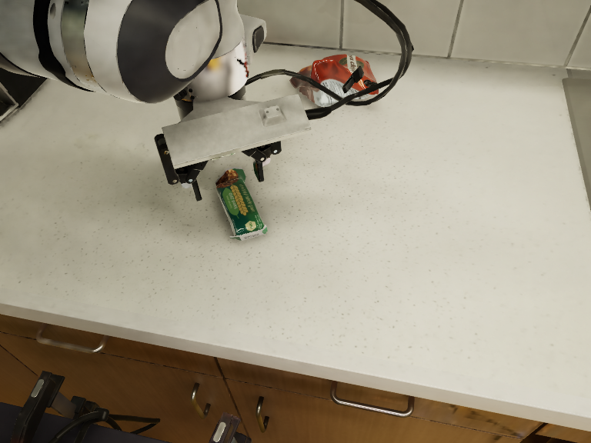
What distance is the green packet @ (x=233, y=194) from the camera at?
The depth is 65.5 centimeters.
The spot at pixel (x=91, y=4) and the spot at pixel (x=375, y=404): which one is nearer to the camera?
Closer: the spot at pixel (x=91, y=4)
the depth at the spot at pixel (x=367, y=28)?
86.8 centimeters or so.
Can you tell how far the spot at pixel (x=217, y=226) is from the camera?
The depth is 65.0 centimeters.
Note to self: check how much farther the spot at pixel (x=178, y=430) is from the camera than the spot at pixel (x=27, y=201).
By about 36.9 centimeters.
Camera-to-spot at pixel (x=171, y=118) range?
That's 80.3 centimeters.
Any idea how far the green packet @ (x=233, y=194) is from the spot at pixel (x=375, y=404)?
Around 35.5 centimeters, point to point.
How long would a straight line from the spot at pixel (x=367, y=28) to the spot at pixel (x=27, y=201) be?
Somewhere around 64.2 centimeters.
